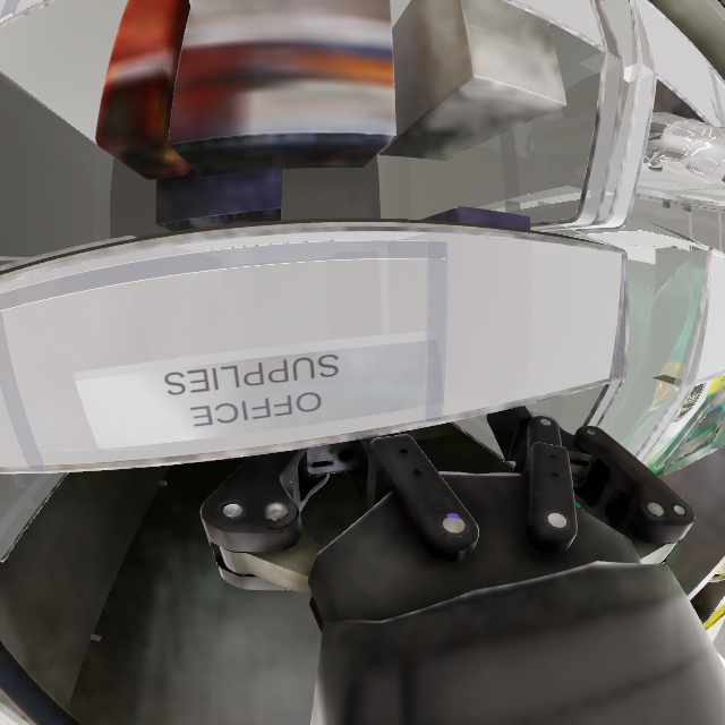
Prompt: Pixel 230,221, left or right of the fingertips, and how much? Use cm. Number only. Positive means right.
Response: -11.3

Prompt: Pixel 463,135, left or right of the fingertips, and how much? Use cm. Number only. Count right as positive.
Response: +0.9

Prompt: Pixel 230,176, left or right of the fingertips, and how much? Use cm. Number only. Use signs: + is right.
Response: -10.5

